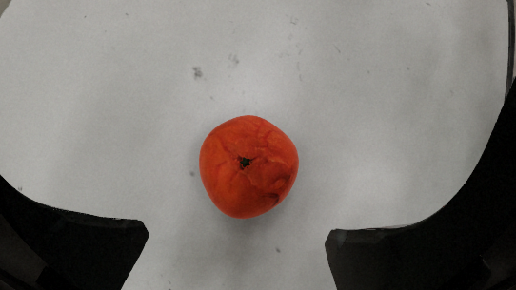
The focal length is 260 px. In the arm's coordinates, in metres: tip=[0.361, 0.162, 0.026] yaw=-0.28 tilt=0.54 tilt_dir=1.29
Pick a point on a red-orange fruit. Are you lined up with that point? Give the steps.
Red-orange fruit: at (236, 176)
Going straight down, the gripper lands at: (238, 214)
Gap right in the image ≈ 0.001 m
Gap up in the image ≈ 0.024 m
Image right, in the arm's axes = (cos(yaw), sin(yaw)) = (cos(-0.28), sin(-0.28)) = (0.961, -0.276)
Image up, in the arm's axes = (-sin(yaw), cos(yaw)) = (0.276, 0.961)
Move = gap right × image right + gap up × image up = 0.001 × (0.961, -0.276) + 0.024 × (0.276, 0.961) = (0.008, 0.023) m
New position = tip + move = (0.361, 0.162) + (0.008, 0.023) = (0.369, 0.185) m
Length of the move = √(0.008² + 0.023²) = 0.024 m
Lined up (within 0.02 m)? 0.024 ≥ 0.02, so no
